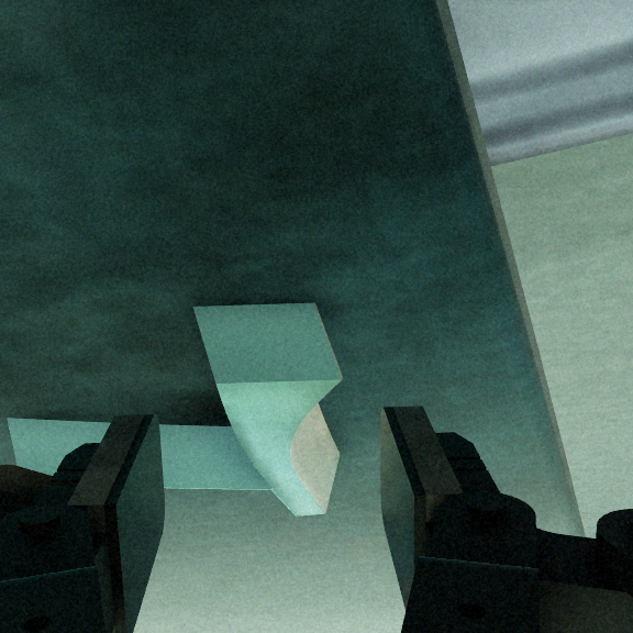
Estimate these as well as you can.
need to line up on the point at (170,501), how much each way
I need it in cm.
Left 2.9 centimetres and down 4.8 centimetres
How far in front of the end effector tip, along its axis, is the point at (271,297), in cm?
Around 0.9 centimetres
How far do I shift left or right to line up with the point at (123,331), in cm?
Left 2.7 centimetres
Q: Based on the wrist camera image, which vertical direction must the end effector shift to point directly at the point at (123,331)?
Up
